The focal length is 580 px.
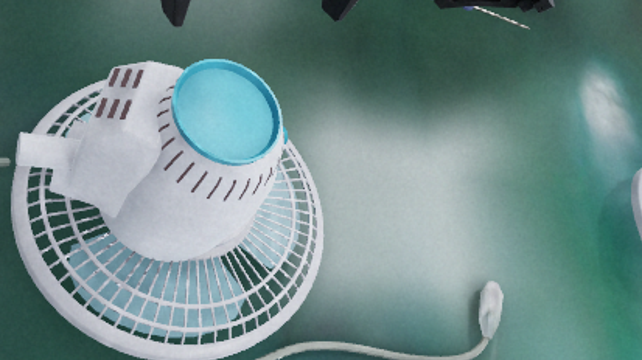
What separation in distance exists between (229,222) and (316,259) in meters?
0.126

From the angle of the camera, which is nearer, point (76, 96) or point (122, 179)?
point (122, 179)

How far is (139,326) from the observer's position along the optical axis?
366 mm

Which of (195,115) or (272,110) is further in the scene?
(272,110)

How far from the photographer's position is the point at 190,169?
291 mm

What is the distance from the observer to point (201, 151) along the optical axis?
0.279 meters

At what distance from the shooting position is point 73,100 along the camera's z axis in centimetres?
40.5

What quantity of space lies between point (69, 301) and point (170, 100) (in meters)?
0.143

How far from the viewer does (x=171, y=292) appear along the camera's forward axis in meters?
0.385

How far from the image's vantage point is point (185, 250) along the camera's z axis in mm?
355

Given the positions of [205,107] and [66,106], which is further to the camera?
[66,106]

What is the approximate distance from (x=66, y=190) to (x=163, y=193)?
3.38 inches

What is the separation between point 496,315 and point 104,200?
35.0 centimetres

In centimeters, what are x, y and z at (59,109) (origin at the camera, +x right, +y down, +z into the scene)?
(-18.0, -4.9, 39.8)

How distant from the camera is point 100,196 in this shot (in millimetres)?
331

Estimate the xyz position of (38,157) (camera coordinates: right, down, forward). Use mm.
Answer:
(-153, -12, 312)

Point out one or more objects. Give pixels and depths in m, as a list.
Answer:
- blue round cap (209, 120): 0.292 m
- white desk fan (170, 211): 0.311 m

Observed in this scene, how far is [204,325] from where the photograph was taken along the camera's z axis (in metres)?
0.383
